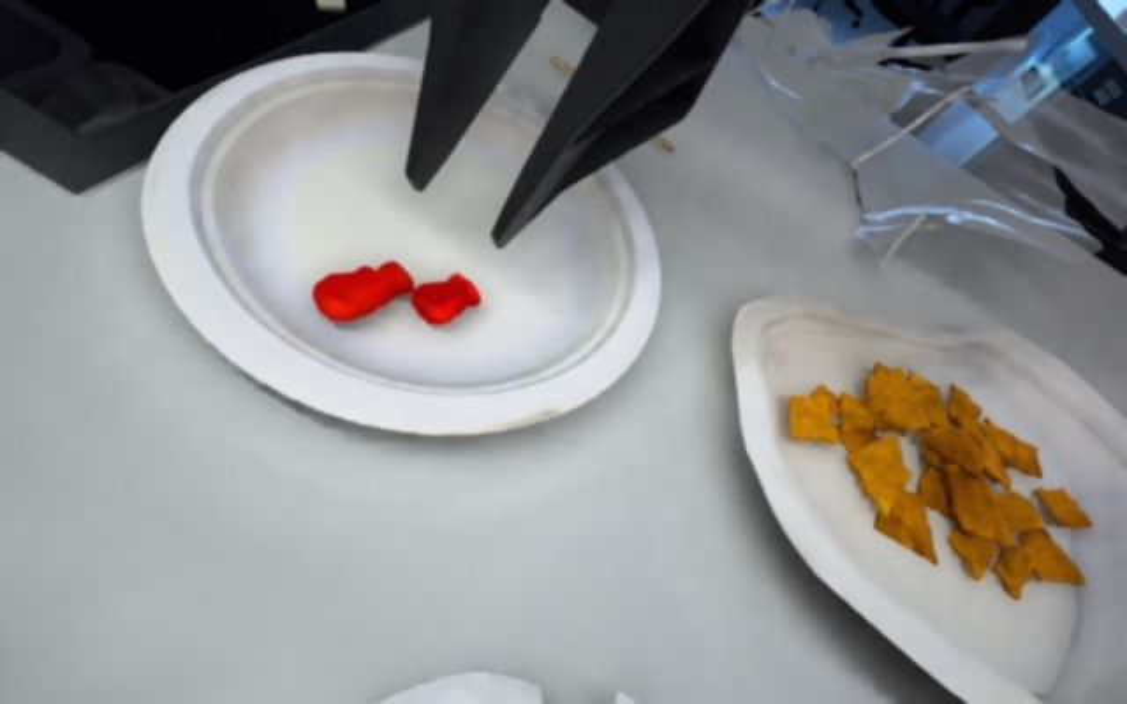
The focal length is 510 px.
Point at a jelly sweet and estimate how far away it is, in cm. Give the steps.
Pixel: (375, 294)
Edge pixels: (315, 303), (413, 281)
Size in pixels = √((413 - 315)² + (303 - 281)²) = 100 px
Real size ≈ 2.8 cm
Distance from the camera = focal length · real size / size in pixels = 510 · 2.8 / 100 = 14.3 cm
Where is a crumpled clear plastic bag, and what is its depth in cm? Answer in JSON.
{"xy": [1008, 139], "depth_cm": 28.5}
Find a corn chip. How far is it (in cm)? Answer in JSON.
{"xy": [1008, 565], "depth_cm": 18.2}
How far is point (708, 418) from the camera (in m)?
0.175
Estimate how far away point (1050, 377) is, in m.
0.239
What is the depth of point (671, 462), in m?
0.161
